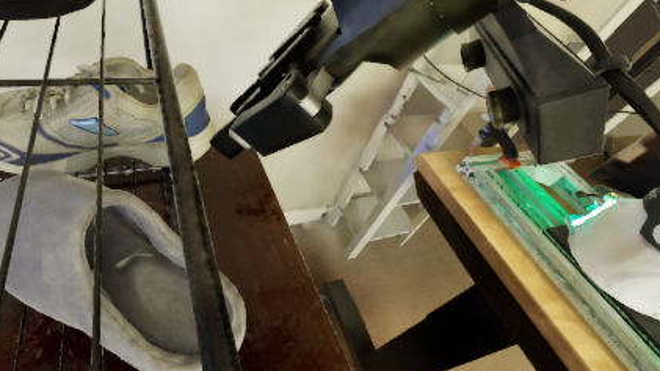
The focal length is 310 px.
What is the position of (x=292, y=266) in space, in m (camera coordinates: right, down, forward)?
(-0.070, 0.122, 0.478)

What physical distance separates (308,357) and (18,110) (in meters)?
0.437

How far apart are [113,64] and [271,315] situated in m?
0.362

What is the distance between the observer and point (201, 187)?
0.508m

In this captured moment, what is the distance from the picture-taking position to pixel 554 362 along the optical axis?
1.810ft

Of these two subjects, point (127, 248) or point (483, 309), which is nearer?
point (127, 248)

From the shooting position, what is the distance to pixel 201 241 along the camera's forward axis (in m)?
0.119

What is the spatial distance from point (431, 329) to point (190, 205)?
77.2 centimetres

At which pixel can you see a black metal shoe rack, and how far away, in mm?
(190, 218), 123 mm

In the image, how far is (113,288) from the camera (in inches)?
8.68

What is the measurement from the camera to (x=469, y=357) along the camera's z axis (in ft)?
2.307

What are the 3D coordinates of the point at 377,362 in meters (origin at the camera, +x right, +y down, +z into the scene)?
(0.105, 0.512, 0.994)

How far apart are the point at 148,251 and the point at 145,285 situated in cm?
3.1

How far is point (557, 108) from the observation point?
14.5 cm

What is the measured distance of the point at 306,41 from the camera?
0.545 feet

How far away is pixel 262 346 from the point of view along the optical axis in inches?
15.54

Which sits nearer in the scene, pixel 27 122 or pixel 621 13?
pixel 27 122

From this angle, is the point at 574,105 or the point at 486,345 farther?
the point at 486,345
